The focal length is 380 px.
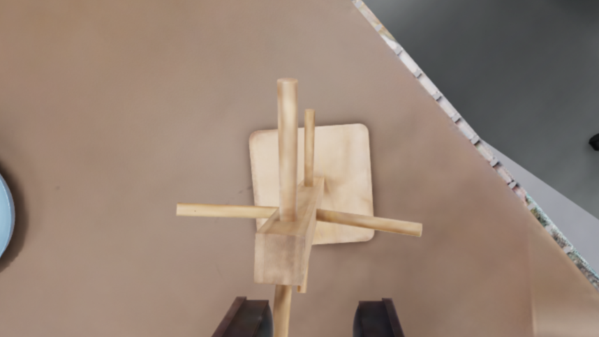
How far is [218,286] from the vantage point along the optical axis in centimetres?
54.5

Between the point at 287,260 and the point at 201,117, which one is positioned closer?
the point at 287,260

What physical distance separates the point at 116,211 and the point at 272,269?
1.453 feet

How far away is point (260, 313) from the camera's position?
149 mm

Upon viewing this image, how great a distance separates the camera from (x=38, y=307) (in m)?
0.575

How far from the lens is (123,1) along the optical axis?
53.3 centimetres

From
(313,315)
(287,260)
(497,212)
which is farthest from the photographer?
(313,315)

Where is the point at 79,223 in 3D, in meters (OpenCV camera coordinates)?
(-0.308, 0.079, 0.560)

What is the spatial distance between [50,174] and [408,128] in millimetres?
503

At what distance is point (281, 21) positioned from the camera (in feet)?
1.680

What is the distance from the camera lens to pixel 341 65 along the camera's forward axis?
1.665 ft

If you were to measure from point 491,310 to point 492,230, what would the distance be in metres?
0.114

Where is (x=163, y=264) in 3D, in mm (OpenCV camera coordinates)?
(-192, 138, 551)

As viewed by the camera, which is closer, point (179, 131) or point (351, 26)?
point (351, 26)

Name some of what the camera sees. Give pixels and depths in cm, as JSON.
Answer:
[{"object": "light wooden mug rack", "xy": [322, 173], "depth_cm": 50.6}]

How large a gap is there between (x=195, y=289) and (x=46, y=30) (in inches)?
16.08

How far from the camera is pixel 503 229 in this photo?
49.7cm

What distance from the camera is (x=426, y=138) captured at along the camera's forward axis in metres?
0.501
